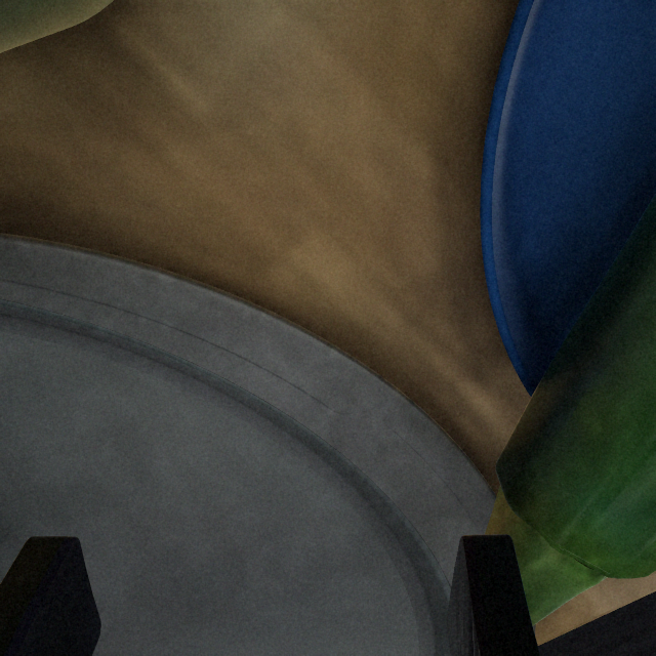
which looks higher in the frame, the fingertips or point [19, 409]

Point [19, 409].

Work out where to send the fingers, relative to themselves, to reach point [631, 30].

Right 6.3 cm, then up 7.3 cm, then forward 5.6 cm.

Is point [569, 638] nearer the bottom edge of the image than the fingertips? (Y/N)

Y.

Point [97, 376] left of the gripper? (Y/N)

Y.

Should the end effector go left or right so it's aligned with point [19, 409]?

Left.

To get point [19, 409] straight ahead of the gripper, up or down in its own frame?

Down.

